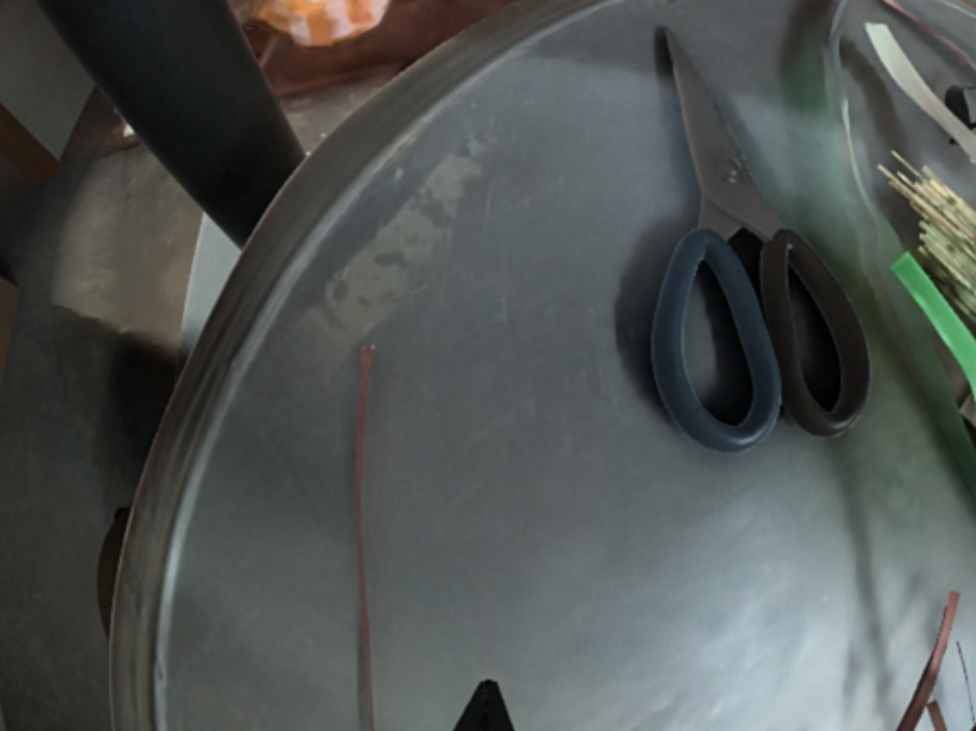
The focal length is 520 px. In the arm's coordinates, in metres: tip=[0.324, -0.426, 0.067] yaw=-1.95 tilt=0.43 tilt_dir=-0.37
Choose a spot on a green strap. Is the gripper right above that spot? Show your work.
Green strap: pixel (923, 291)
Spot straight below the gripper: (497, 630)
Offset right in the image ≈ 0.158 m
Offset up in the image ≈ 0.103 m
Image right, in the arm's axes = (cos(yaw), sin(yaw)) = (cos(-1.95), sin(-1.95)) = (-0.370, -0.929)
Image up, in the arm's axes = (-sin(yaw), cos(yaw)) = (0.929, -0.370)
Move = offset right × image right + offset up × image up = 0.158 × (-0.370, -0.929) + 0.103 × (0.929, -0.370) = (0.037, -0.185) m
New position = tip + move = (0.324, -0.426) + (0.037, -0.185) = (0.361, -0.611) m
Distance to move = √(0.037² + (-0.185)²) = 0.189 m
Lined up (within 0.02 m)? 0.189 ≥ 0.02, so no
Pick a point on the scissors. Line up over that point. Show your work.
Scissors: pixel (770, 359)
Spot straight below the gripper: (497, 630)
Offset right in the image ≈ 0.091 m
Offset up in the image ≈ 0.083 m
Image right, in the arm's axes = (cos(yaw), sin(yaw)) = (cos(-1.95), sin(-1.95)) = (-0.370, -0.929)
Image up, in the arm's axes = (-sin(yaw), cos(yaw)) = (0.929, -0.370)
Move = offset right × image right + offset up × image up = 0.091 × (-0.370, -0.929) + 0.083 × (0.929, -0.370) = (0.043, -0.115) m
New position = tip + move = (0.324, -0.426) + (0.043, -0.115) = (0.367, -0.541) m
Distance to move = √(0.043² + (-0.115)²) = 0.123 m
Lined up to begin with (within 0.02 m)? 0.123 ≥ 0.02, so no
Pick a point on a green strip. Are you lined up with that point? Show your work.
Green strip: pixel (964, 448)
Spot straight below the gripper: (497, 630)
Offset right in the image ≈ 0.184 m
Offset up in the image ≈ 0.043 m
Image right, in the arm's axes = (cos(yaw), sin(yaw)) = (cos(-1.95), sin(-1.95)) = (-0.370, -0.929)
Image up, in the arm's axes = (-sin(yaw), cos(yaw)) = (0.929, -0.370)
Move = offset right × image right + offset up × image up = 0.184 × (-0.370, -0.929) + 0.043 × (0.929, -0.370) = (-0.028, -0.187) m
New position = tip + move = (0.324, -0.426) + (-0.028, -0.187) = (0.296, -0.613) m
Distance to move = √((-0.028)² + (-0.187)²) = 0.189 m
Lined up (within 0.02 m)? 0.189 ≥ 0.02, so no
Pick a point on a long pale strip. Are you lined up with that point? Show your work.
Long pale strip: pixel (903, 69)
Spot straight below the gripper: (497, 630)
Offset right in the image ≈ 0.225 m
Offset up in the image ≈ 0.245 m
Image right, in the arm's axes = (cos(yaw), sin(yaw)) = (cos(-1.95), sin(-1.95)) = (-0.370, -0.929)
Image up, in the arm's axes = (-sin(yaw), cos(yaw)) = (0.929, -0.370)
Move = offset right × image right + offset up × image up = 0.225 × (-0.370, -0.929) + 0.245 × (0.929, -0.370) = (0.144, -0.300) m
New position = tip + move = (0.324, -0.426) + (0.144, -0.300) = (0.468, -0.726) m
Distance to move = √(0.144² + (-0.300)²) = 0.333 m
Lined up (within 0.02 m)? 0.333 ≥ 0.02, so no
